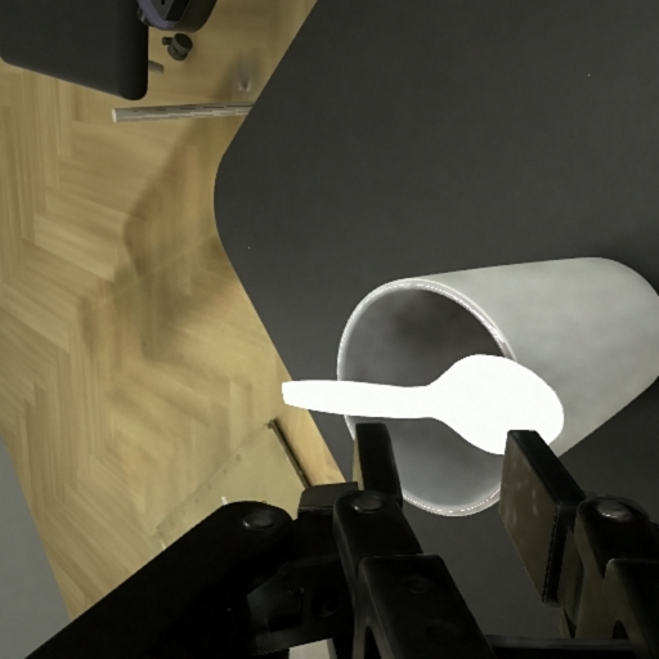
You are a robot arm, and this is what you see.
Taking depth into account, the white plastic spoon at 478,402 and point 345,70 are 25.6 centimetres apart.
In this image, the depth of the white plastic spoon at 478,402 is roughly 23.4 centimetres.
Of point 236,353 and point 318,44, the camera is closer to point 318,44.
Judging by eye, point 282,479 is 179.3 centimetres from the camera.
From where the picture was taken, point 345,70 is about 41.8 centimetres away.
Judging by eye, point 454,231 is 38.4 centimetres from the camera.
